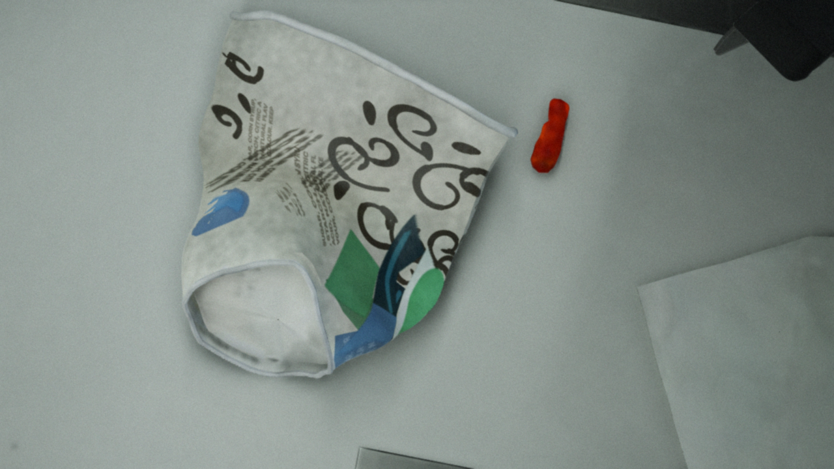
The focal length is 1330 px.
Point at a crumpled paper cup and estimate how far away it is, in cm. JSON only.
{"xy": [395, 178], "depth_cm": 44.8}
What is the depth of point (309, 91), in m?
0.450
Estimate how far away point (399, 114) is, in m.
0.445
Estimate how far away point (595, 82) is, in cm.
50.1
